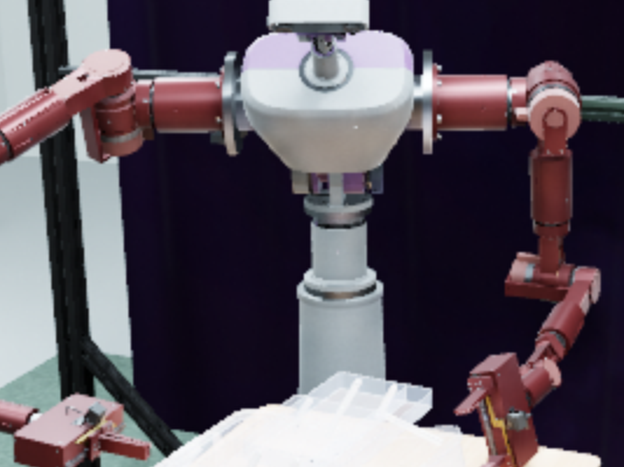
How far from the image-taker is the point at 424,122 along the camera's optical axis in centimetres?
259.0

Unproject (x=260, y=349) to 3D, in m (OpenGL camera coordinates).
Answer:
(-0.130, -0.292, -3.961)

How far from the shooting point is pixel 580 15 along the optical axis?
336.7cm

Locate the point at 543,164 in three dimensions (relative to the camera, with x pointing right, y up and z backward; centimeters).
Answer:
(40.4, 12.0, -273.4)

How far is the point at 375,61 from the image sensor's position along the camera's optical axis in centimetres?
258.7

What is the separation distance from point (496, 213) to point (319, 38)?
1218 millimetres

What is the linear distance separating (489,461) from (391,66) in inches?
26.66

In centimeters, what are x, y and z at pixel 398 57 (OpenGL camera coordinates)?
(14.3, 29.0, -258.8)

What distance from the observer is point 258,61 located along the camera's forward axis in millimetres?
2604

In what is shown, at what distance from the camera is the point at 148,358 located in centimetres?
411.1

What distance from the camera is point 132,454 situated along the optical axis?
7.271 feet

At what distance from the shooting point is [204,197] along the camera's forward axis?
3.89 meters

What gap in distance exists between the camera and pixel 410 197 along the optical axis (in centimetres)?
366.1

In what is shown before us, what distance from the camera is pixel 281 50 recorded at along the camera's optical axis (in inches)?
102.84
